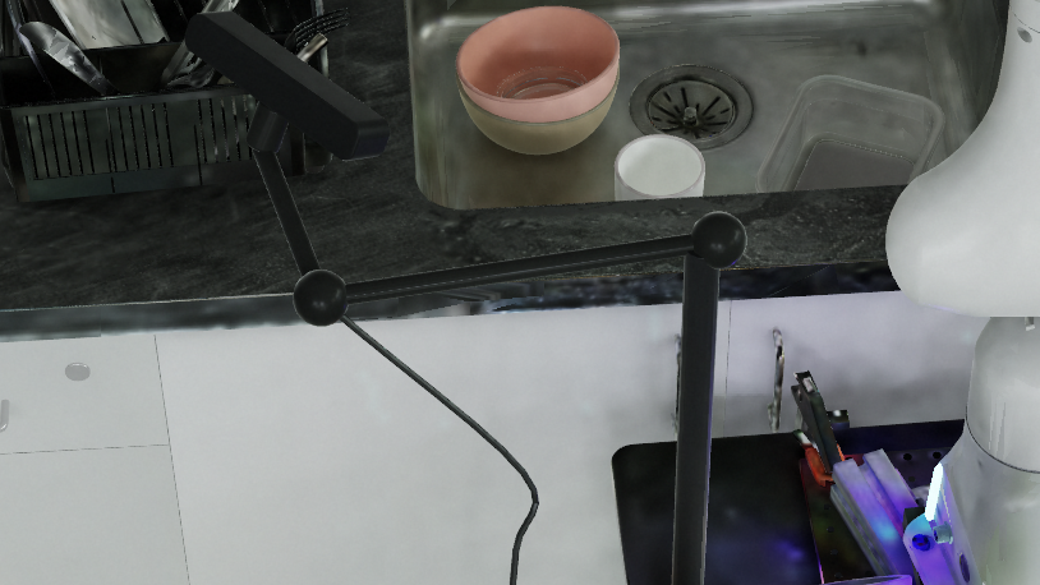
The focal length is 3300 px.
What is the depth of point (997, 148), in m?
2.296
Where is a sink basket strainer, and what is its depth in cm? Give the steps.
Position in the image: (714, 111)
Opposite edges: (648, 109), (733, 109)
Apparent size = 733 − 648 = 85 px
Real size ≈ 8.0 cm
Depth = focal length × real size ÷ apparent size = 3300 × 8.0 ÷ 85 = 310.6 cm
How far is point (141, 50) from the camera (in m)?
2.724
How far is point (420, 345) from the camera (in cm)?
283.0
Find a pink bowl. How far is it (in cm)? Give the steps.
Position in the image: (576, 32)
Opposite edges: (456, 64), (618, 64)
Apparent size = 618 − 456 = 162 px
Real size ≈ 15.2 cm
Depth = focal length × real size ÷ apparent size = 3300 × 15.2 ÷ 162 = 309.6 cm
